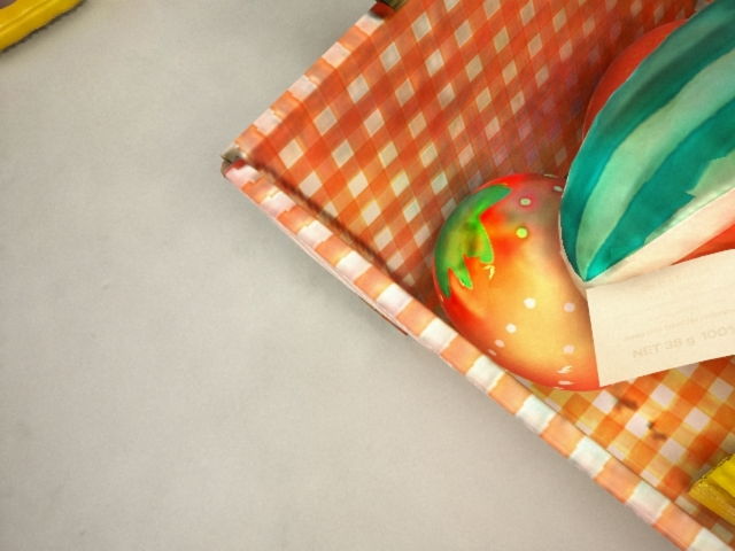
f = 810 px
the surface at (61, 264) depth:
28 centimetres
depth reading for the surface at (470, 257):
20 centimetres
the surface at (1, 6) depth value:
34 centimetres
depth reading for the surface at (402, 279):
23 centimetres
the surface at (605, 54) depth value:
24 centimetres
